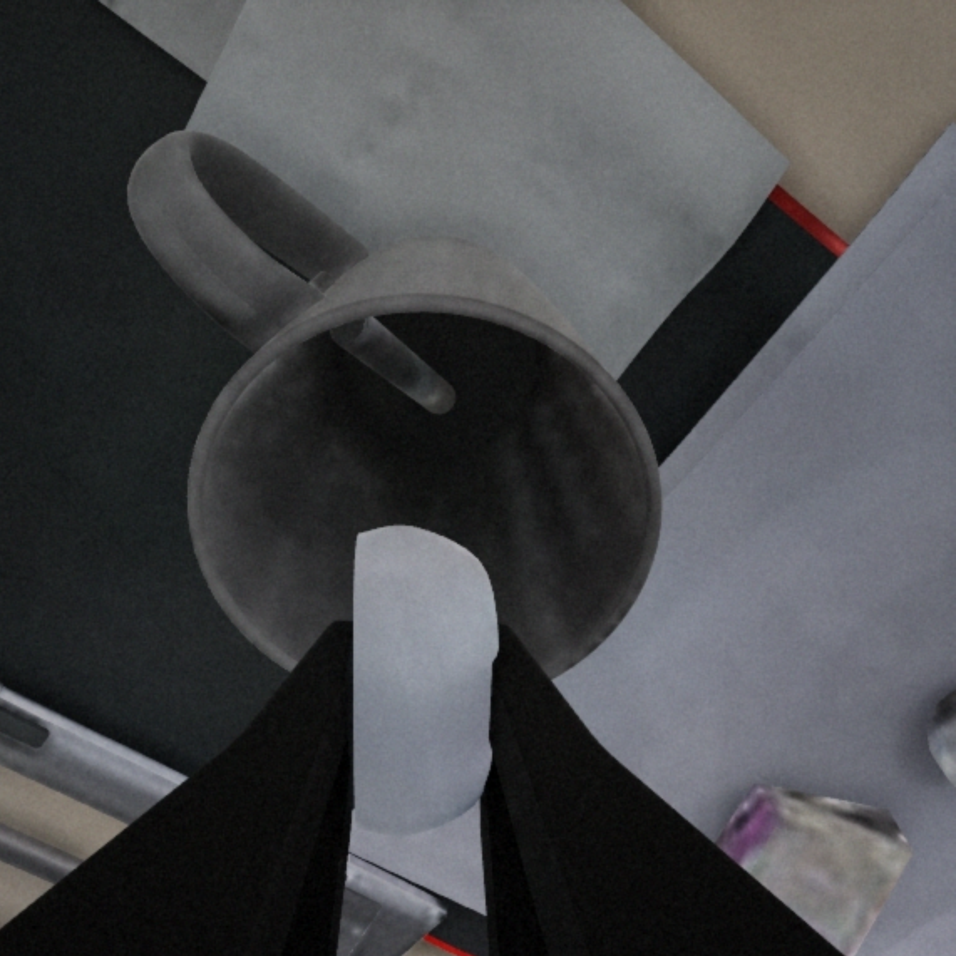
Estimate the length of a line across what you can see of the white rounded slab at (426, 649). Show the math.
True size ≈ 3.4 cm
Opposite edges: (426, 531), (426, 830)
Size in pixels = 830 - 531 = 299 px
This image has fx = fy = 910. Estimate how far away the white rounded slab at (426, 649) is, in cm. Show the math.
Depth = focal length × true size / size in pixels = 910 × 3.4 / 299 = 10.3 cm
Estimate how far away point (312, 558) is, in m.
0.203
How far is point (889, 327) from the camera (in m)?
0.242
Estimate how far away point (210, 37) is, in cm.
21.2
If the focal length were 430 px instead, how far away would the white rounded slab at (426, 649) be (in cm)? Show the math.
Depth = focal length × true size / size in pixels = 430 × 3.4 / 299 = 4.9 cm
